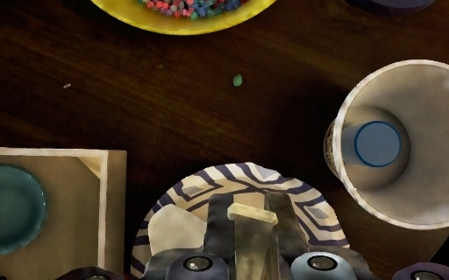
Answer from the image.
How far in front of the tool tip does the blue cylinder sit along the approach axis, ignoring sideways offset? Answer in cm. Just the number.
17.0
how far sideways is the blue cylinder from the tool tip
Answer in cm. Just the number. Use signs: + is left.
-7.7
